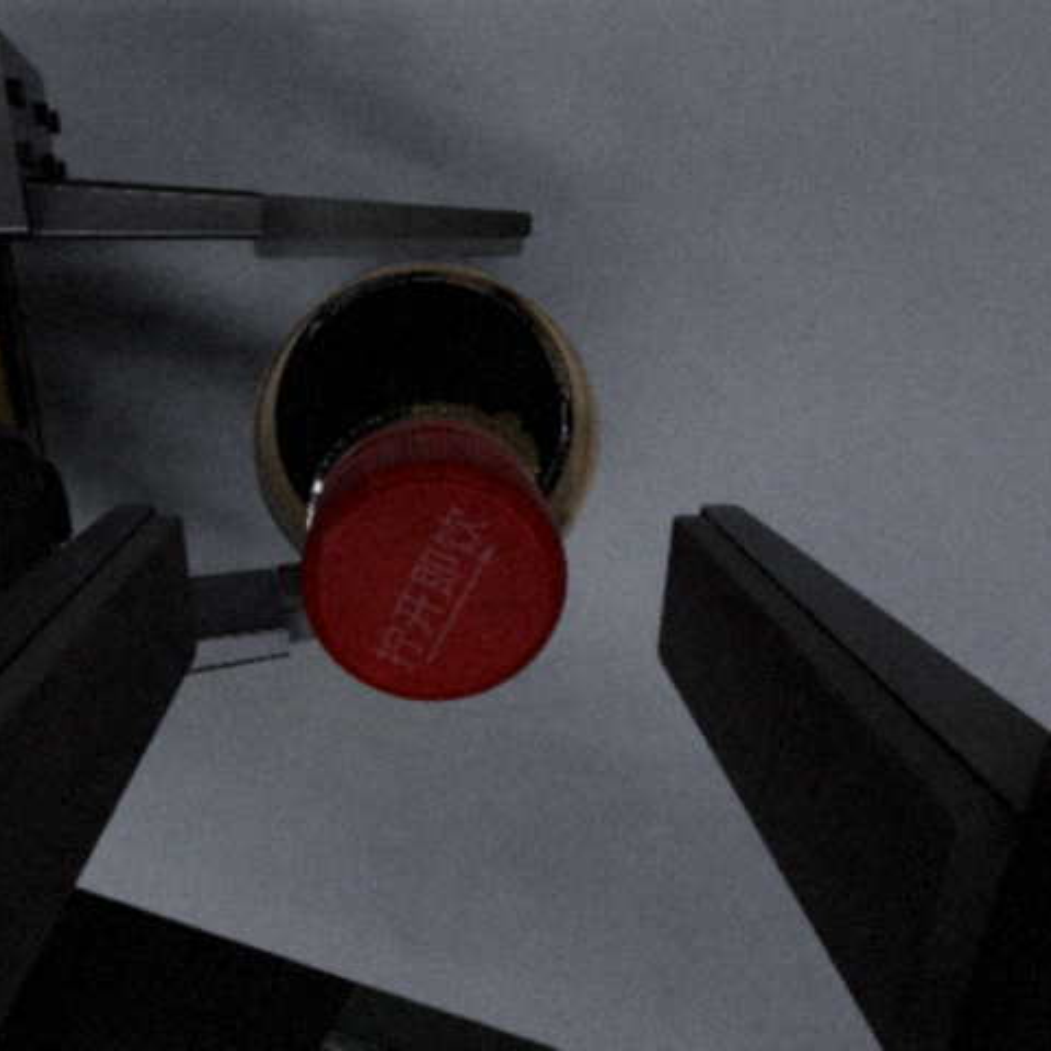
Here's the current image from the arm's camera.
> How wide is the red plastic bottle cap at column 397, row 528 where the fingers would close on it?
2.9 cm
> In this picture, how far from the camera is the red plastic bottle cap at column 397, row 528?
8.2 cm
